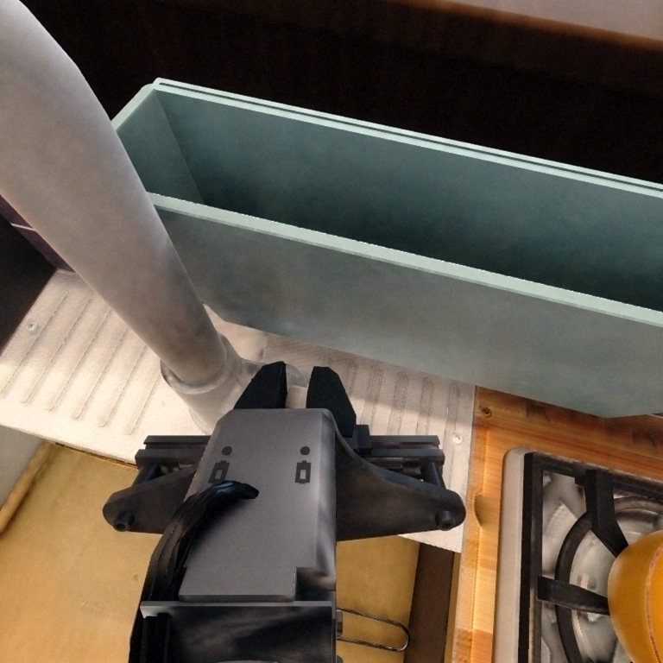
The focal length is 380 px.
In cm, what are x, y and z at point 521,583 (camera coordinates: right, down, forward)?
(10.1, 13.4, 20.2)

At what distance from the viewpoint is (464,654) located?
199 millimetres

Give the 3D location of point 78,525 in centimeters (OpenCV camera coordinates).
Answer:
(-20.1, 15.4, 30.2)

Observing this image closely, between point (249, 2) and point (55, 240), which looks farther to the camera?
point (249, 2)

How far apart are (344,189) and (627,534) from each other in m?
0.244

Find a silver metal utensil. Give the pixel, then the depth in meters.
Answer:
[396,649], 0.252 meters

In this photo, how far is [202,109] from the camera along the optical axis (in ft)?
0.420

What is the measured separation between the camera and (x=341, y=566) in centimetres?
29.3

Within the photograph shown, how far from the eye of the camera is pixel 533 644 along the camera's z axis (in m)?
0.185

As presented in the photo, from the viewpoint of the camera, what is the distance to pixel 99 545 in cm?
29.6

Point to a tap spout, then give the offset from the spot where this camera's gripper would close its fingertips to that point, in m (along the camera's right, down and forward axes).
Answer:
(91,214), offset (-0.037, -0.049, -0.085)

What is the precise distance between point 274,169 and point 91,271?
78mm

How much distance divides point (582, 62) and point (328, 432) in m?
0.240

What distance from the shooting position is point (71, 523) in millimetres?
303

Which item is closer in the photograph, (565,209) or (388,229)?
(565,209)

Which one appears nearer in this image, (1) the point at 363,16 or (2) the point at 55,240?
(2) the point at 55,240

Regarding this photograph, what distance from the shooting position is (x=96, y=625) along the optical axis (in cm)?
27.1

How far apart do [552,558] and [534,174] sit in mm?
205

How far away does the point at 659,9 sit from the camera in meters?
0.200
